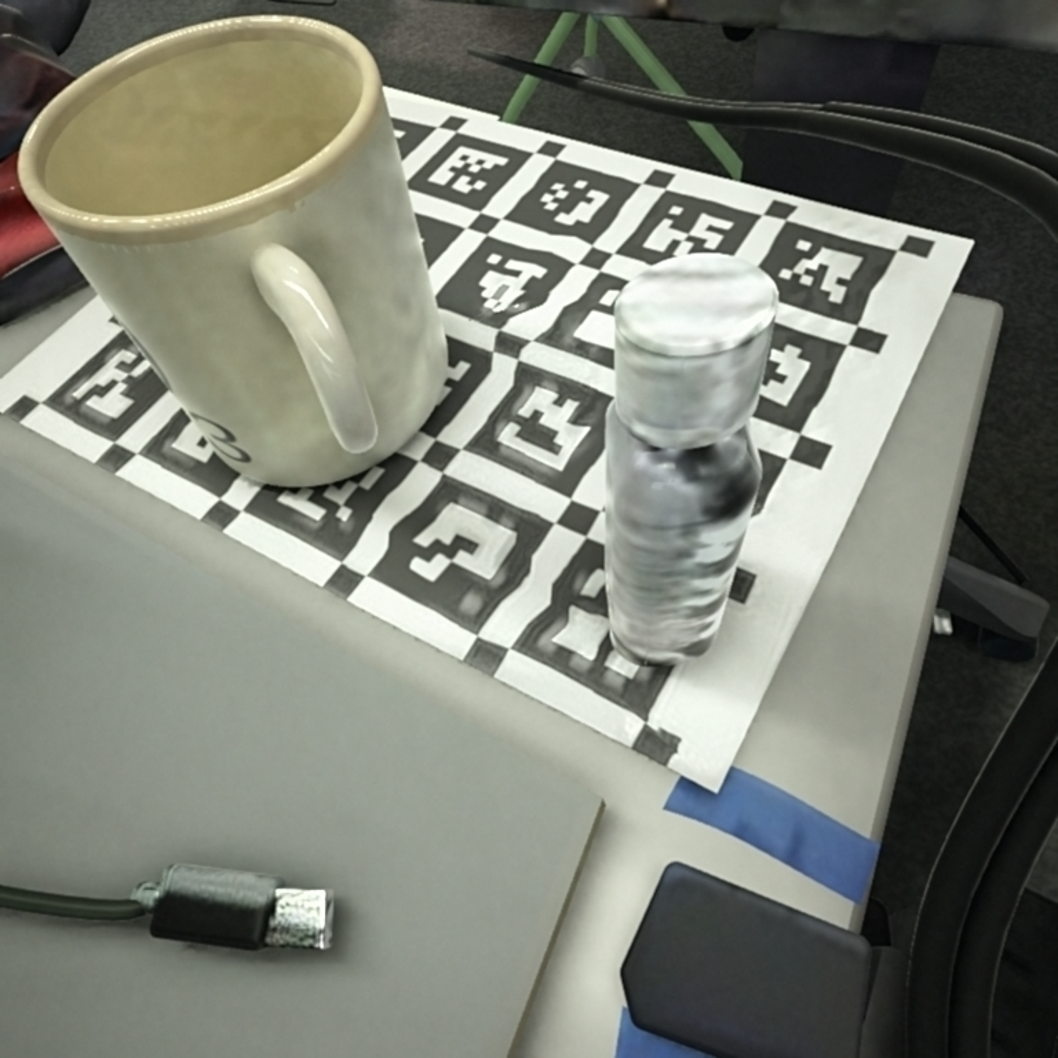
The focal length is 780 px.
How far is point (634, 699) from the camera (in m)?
0.191
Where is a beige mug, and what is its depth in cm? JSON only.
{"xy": [266, 232], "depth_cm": 16.6}
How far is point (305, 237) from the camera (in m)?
0.171
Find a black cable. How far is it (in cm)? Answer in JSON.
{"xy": [250, 898], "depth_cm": 15.8}
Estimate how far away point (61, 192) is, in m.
0.189
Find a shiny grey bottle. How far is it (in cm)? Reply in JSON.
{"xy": [656, 506], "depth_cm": 13.7}
